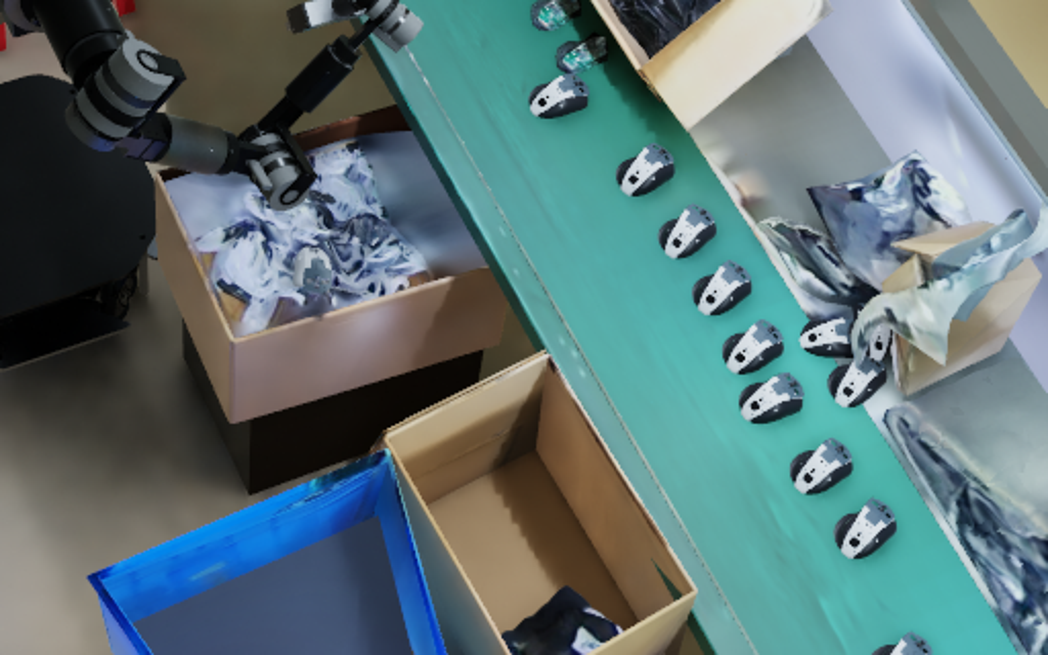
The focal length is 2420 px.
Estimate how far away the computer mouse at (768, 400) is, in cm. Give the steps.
Physical size ≈ 11.4 cm
Endpoints: (741, 411), (802, 388)
Apparent size = √((802 − 741)² + (411 − 388)²) = 65 px
Distance from the camera = focal length × physical size / apparent size = 2420 × 11.4 / 65 = 424.4 cm
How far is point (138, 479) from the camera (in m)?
4.748
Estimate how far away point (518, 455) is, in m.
4.357
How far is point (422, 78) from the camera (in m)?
4.404
